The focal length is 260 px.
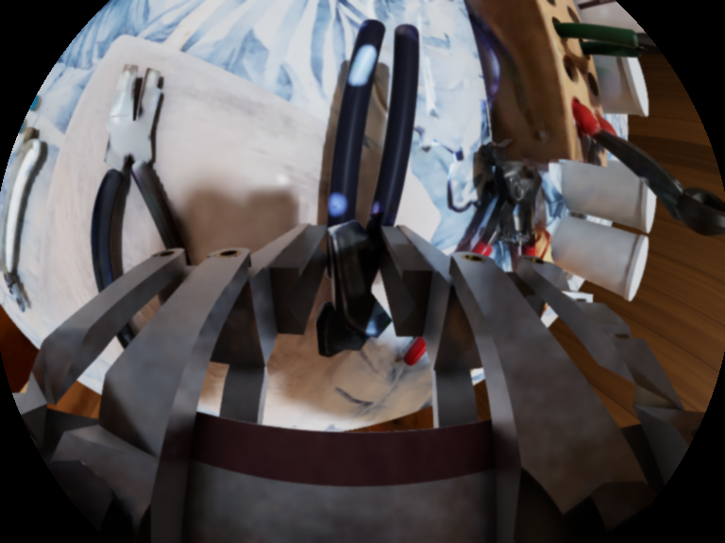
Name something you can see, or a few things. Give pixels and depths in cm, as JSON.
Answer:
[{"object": "red handled tile nippers", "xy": [516, 177], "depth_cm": 15.3}, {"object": "black handled pliers", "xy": [118, 118], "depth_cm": 7.7}, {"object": "white tub", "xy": [580, 247], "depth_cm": 21.0}]

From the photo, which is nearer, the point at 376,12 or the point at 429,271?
the point at 429,271

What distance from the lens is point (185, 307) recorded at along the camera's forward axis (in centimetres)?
2.7

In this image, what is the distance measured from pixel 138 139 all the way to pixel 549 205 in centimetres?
36.5

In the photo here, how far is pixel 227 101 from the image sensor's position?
114 millimetres

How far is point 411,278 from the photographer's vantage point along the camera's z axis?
2.41 inches

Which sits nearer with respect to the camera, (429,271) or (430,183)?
(429,271)

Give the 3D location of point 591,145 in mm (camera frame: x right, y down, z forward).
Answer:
(171, -94, 119)

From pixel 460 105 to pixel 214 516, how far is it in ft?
0.747

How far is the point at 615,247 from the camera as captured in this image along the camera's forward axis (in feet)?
0.550

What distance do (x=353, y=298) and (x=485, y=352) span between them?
0.325 ft

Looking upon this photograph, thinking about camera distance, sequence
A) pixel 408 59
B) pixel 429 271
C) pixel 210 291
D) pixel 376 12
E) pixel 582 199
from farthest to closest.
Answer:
1. pixel 582 199
2. pixel 376 12
3. pixel 408 59
4. pixel 429 271
5. pixel 210 291

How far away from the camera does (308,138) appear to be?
13.8 cm

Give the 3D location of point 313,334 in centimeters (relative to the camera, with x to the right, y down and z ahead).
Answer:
(-3.6, 4.6, 18.2)

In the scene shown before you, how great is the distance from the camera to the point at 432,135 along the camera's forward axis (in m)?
0.163

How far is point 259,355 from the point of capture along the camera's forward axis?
0.175 feet

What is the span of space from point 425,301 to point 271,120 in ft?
0.447

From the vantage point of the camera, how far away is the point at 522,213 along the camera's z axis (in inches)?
7.20
